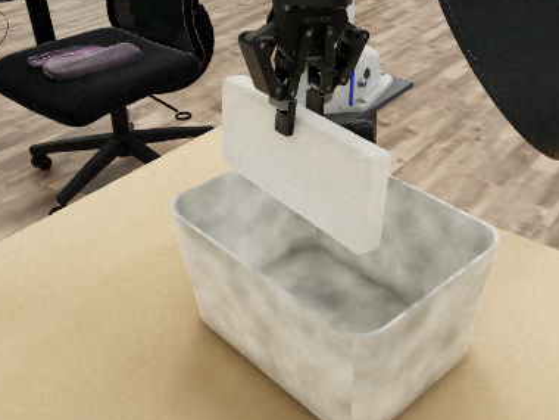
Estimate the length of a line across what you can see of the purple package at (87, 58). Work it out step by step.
Physical size ≈ 28.9 cm
Edges: (42, 68), (138, 48)
Size in pixels = √((138 - 42)² + (68 - 48)²) = 98 px
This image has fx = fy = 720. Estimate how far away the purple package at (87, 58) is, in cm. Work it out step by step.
Depth = focal length · physical size / size in pixels = 720 · 28.9 / 98 = 212.3 cm
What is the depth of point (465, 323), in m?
0.742
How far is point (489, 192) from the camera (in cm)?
251.0
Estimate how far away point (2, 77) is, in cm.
221.1
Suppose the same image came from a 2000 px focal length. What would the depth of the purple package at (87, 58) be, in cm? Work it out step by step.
Depth = focal length · physical size / size in pixels = 2000 · 28.9 / 98 = 589.8 cm
